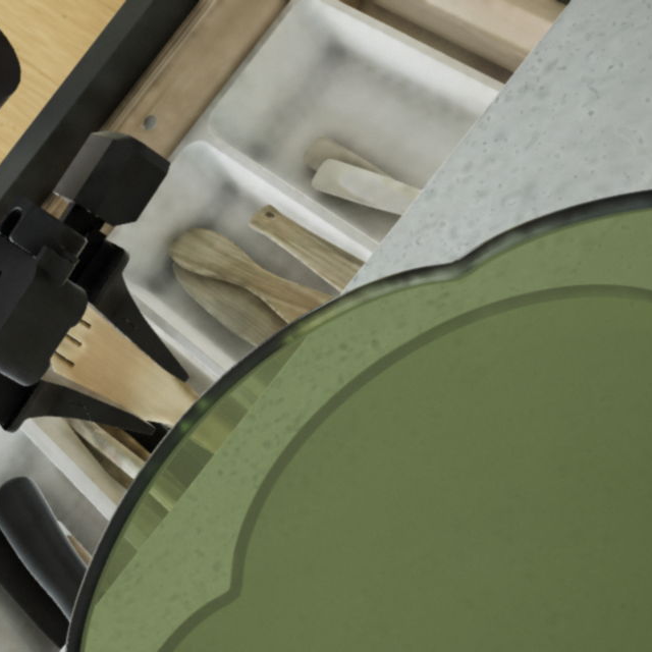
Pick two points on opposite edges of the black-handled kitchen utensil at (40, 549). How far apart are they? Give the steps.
True span ≈ 2.7 cm
Endpoints: (22, 561), (65, 533)
Apparent span = √((65 − 22)² + (561 − 533)²) = 51 px
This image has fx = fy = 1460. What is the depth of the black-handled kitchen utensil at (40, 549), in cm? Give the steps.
Depth = focal length × true span ÷ apparent span = 1460 × 2.7 ÷ 51 = 77.3 cm
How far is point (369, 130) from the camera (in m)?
0.790
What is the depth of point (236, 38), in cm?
79.4
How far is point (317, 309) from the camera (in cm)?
27.0
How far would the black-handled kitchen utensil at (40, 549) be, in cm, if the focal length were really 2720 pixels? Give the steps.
Depth = focal length × true span ÷ apparent span = 2720 × 2.7 ÷ 51 = 144.0 cm
